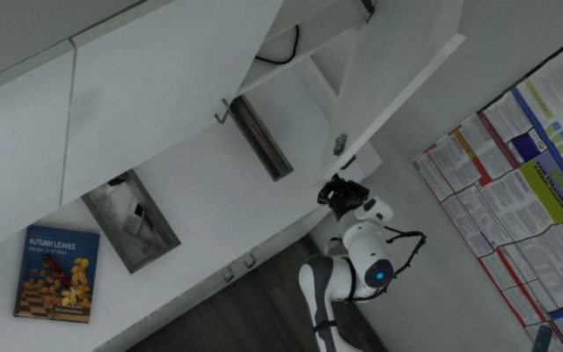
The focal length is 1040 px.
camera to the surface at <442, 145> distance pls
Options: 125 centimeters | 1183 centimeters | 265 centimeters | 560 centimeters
265 centimeters
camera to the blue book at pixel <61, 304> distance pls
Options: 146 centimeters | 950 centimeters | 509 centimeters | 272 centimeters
272 centimeters
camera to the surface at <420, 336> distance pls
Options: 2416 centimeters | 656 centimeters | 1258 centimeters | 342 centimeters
342 centimeters
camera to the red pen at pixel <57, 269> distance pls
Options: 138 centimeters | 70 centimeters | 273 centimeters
273 centimeters
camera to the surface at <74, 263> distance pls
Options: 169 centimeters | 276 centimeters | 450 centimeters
276 centimeters
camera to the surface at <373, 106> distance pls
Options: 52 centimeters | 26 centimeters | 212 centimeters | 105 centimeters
212 centimeters
